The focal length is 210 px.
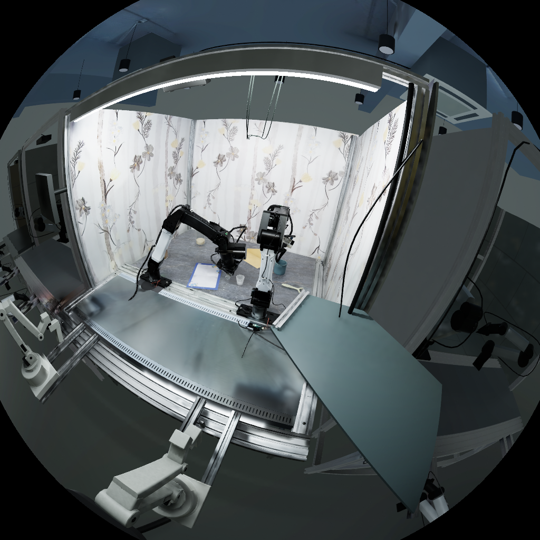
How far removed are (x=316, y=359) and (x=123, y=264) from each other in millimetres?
1282

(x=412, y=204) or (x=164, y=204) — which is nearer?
(x=412, y=204)

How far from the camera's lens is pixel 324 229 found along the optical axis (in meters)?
1.470

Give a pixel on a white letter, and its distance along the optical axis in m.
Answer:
(201,279), 1.105 m

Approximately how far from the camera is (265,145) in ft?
4.196

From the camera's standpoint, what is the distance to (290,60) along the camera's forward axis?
0.780 ft

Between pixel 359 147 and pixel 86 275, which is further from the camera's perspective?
pixel 359 147

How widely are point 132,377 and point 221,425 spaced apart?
0.358 metres

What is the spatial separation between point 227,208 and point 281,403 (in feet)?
4.665

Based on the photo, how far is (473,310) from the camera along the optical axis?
0.473 meters

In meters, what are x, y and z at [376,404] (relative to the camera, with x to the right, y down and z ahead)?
(0.180, 0.226, 0.264)

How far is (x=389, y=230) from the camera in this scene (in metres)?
0.376

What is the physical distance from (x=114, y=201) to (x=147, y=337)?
792 mm

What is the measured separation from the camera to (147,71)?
0.278 m

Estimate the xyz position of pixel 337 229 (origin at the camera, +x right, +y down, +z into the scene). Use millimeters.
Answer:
(470, -282, 1372)

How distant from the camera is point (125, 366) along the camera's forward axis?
57.1 cm

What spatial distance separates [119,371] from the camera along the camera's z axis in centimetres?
54.4

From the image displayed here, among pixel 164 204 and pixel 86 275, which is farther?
pixel 164 204
